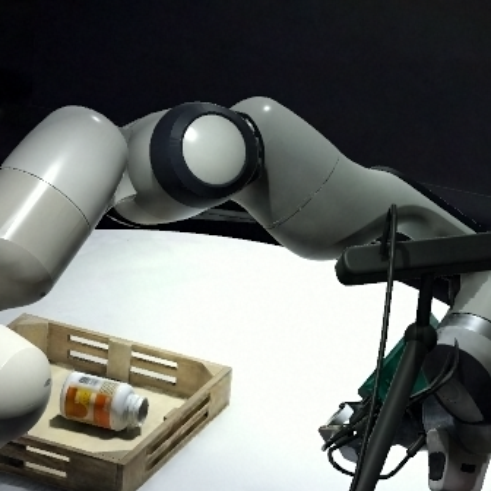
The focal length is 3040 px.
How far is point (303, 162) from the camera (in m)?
3.054
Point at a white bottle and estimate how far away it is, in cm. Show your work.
Pixel: (98, 396)
Endpoints: (61, 392), (147, 413)
Span in pixels = sqrt((147 - 61)**2 + (413 - 392)**2) = 89 px
Actual span ~ 10.3 cm
Distance from the camera = focal length * actual span / span in pixels = 3040 * 10.3 / 89 = 351.8 cm
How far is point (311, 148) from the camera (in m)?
3.064
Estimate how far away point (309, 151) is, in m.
3.060
